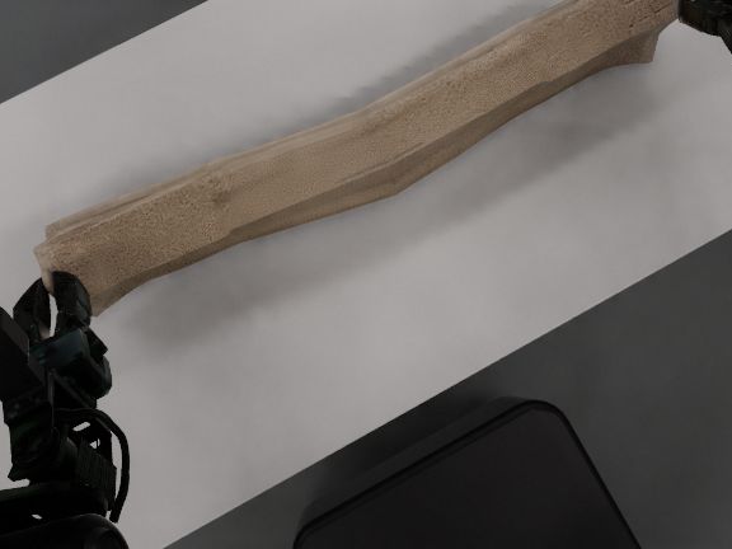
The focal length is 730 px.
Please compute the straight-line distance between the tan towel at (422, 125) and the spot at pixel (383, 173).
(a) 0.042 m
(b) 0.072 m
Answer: (b)
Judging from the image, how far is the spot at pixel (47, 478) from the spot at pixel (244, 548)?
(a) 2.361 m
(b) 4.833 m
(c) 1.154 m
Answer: (c)
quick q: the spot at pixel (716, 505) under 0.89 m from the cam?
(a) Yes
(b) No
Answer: (b)
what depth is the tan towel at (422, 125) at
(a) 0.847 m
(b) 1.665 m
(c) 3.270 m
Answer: (a)
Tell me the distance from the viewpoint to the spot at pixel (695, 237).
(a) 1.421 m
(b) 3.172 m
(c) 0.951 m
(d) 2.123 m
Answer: (c)
